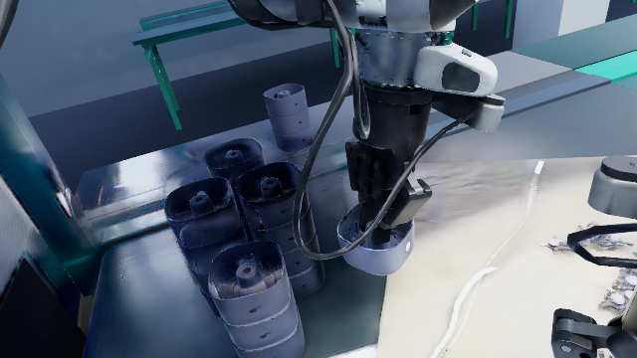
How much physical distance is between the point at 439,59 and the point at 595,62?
3.173 feet

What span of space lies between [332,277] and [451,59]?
349 mm

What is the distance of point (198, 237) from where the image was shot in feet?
1.480

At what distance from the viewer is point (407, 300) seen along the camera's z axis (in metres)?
0.501

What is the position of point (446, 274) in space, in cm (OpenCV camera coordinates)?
(17.3, 13.0, 52.6)

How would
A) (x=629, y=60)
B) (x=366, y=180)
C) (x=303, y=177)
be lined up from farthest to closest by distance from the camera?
(x=629, y=60)
(x=366, y=180)
(x=303, y=177)

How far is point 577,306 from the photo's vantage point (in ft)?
1.462

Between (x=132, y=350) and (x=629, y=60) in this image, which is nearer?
(x=132, y=350)

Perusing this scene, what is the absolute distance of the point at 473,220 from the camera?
23.89 inches

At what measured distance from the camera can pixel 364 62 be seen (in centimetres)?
34.5

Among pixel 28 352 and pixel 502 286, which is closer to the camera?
pixel 502 286

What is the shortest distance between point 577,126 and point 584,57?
409mm

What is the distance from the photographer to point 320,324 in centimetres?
49.6

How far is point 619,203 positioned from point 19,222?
3.310ft

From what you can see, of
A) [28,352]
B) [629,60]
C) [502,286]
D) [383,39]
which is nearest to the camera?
[383,39]

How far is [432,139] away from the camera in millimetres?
368

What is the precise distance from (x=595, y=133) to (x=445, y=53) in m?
0.619

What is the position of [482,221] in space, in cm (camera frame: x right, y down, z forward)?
(25.3, 6.5, 60.2)

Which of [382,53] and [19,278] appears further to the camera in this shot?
[19,278]

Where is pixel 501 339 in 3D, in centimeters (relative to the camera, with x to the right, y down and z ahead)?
(20.0, 17.6, 42.7)

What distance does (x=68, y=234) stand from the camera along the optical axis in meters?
0.649

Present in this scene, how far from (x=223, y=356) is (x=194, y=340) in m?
0.052

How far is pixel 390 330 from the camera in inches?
18.14
